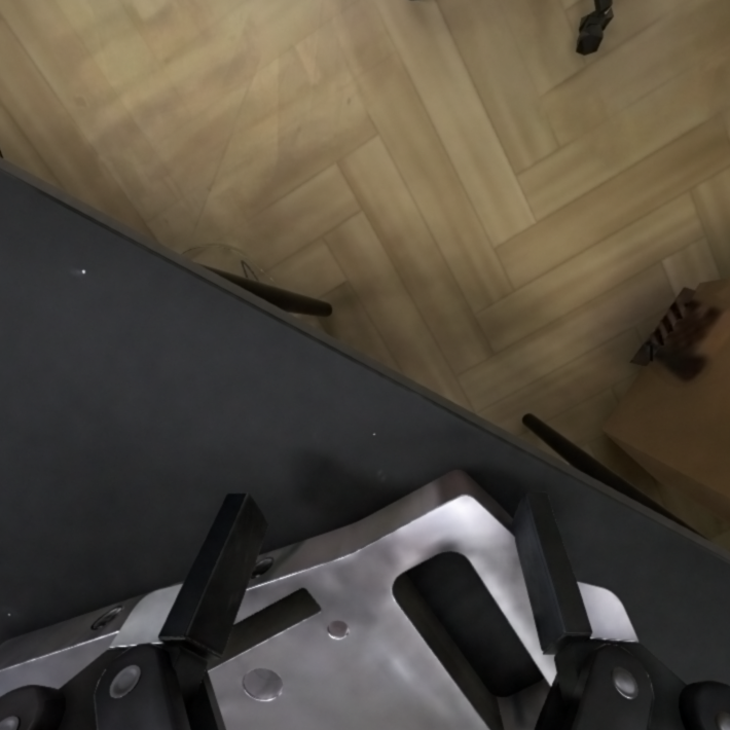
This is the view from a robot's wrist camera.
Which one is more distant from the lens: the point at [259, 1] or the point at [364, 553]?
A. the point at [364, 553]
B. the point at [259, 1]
B

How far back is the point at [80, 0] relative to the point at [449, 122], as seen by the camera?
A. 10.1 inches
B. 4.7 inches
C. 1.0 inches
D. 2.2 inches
B

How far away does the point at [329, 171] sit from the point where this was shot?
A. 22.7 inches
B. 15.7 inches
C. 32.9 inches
C

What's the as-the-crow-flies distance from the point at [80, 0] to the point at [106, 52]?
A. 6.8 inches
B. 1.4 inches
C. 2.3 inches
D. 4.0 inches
D

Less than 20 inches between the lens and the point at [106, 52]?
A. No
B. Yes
A

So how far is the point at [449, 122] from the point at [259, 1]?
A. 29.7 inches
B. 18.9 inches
B

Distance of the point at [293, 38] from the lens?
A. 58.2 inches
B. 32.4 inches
B

